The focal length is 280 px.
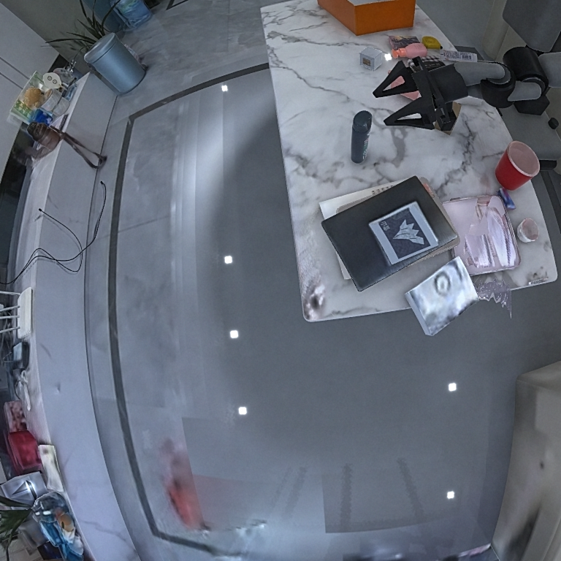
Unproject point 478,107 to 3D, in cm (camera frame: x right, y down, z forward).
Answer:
(47.9, -41.8, 46.6)

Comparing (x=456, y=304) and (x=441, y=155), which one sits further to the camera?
(x=441, y=155)

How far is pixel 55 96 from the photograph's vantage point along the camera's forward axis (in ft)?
3.038

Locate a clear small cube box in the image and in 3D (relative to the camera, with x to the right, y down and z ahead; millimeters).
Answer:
(374, 58), at (227, -535, 500)

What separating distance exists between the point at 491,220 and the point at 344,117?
1.242ft

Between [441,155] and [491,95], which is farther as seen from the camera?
[441,155]

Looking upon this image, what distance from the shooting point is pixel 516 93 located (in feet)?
0.733

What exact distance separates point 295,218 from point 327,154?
0.514 feet

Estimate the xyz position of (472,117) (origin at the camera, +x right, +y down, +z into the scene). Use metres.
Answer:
(0.451, -0.383, 0.467)

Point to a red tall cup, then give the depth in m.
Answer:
(522, 166), 0.395 m

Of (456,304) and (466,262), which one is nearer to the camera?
(456,304)

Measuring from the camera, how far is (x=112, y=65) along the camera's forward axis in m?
1.106

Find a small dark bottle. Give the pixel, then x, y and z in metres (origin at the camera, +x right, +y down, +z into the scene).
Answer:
(361, 123), at (0.132, -0.254, 0.390)

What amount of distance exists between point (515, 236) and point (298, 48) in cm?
73.5

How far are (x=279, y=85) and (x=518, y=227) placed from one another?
645 millimetres

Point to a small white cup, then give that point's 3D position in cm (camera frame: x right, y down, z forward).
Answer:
[527,233], at (50.4, -9.6, 40.7)

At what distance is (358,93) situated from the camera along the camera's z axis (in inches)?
21.27

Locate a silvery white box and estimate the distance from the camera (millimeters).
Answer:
(441, 306), 403 millimeters

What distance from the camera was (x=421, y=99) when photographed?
11.74 inches

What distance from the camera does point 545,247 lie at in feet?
1.298

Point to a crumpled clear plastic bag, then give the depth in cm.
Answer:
[484,292], 41.5 cm

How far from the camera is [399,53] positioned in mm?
511

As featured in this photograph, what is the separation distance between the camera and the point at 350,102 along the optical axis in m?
0.540
